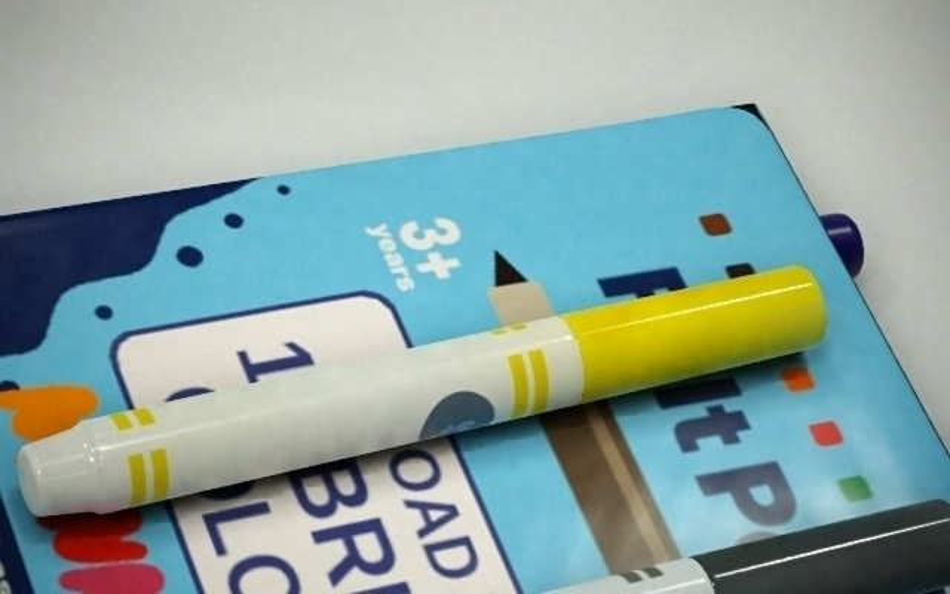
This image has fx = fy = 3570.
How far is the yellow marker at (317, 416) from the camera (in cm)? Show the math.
Actual size ≈ 9.4 cm
Opposite edges: (19, 483), (581, 358)
Apparent size = √((581 − 19)² + (483 − 358)²) = 576 px
Distance from the camera = focal length × actual size / apparent size = 3570 × 9.4 / 576 = 58.3 cm
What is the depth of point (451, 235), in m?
0.609
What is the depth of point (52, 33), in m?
0.646
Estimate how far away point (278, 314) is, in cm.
59.1
